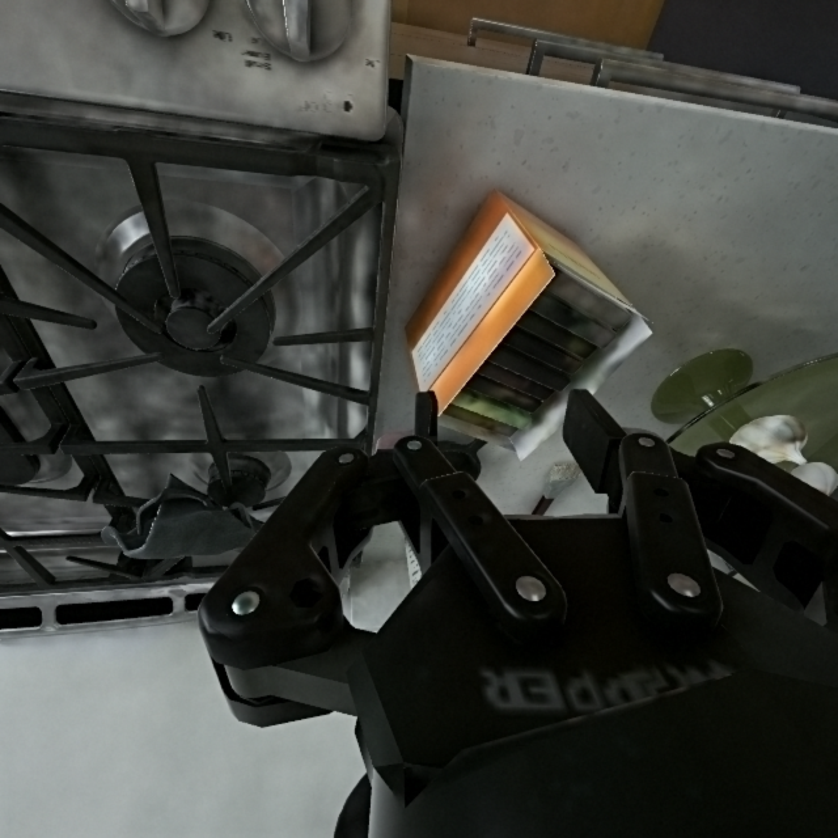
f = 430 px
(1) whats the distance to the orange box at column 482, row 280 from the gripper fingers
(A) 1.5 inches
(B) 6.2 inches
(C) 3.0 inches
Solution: B
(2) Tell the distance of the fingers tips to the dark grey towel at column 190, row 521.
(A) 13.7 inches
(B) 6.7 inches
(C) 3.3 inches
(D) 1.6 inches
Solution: A
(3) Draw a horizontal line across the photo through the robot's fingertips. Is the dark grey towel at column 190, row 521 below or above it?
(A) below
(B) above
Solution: A
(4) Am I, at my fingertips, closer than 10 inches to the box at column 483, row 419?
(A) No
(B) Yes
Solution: B
